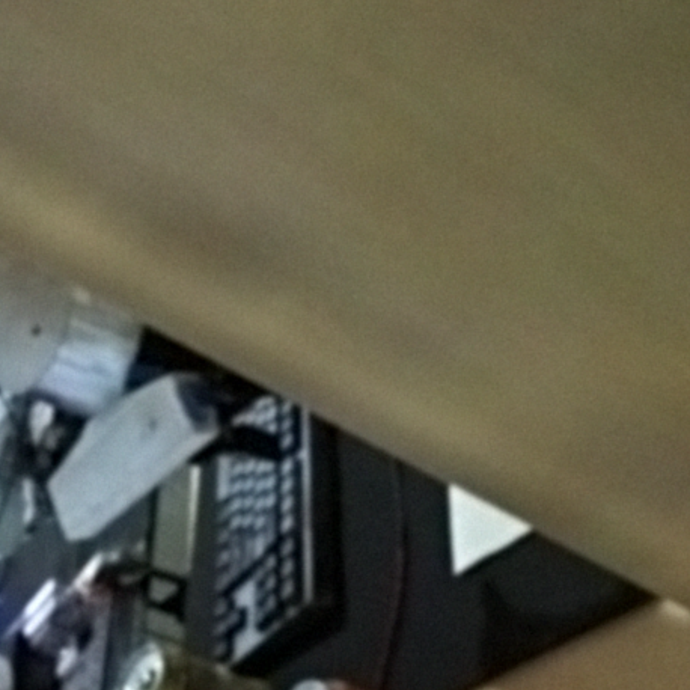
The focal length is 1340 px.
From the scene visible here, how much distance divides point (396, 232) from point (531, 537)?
1.593 ft

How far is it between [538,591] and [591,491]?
12.79 inches

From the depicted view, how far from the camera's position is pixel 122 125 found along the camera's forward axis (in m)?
0.41

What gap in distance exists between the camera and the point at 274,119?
41.0 centimetres

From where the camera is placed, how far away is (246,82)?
1.309 ft

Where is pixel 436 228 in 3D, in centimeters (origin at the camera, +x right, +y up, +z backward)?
(3.0, 3.9, -44.4)

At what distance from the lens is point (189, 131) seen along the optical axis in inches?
16.21

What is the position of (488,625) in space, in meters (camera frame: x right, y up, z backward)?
(0.095, -0.185, -0.883)

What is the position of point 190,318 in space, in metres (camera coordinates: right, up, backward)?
(-0.055, 0.009, -0.471)

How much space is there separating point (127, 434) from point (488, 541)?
290mm

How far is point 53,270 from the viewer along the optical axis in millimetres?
452

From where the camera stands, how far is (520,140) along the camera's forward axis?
0.42 metres

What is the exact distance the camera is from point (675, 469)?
0.54 meters

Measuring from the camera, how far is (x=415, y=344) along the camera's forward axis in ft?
1.59

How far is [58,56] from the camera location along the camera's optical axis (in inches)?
15.36
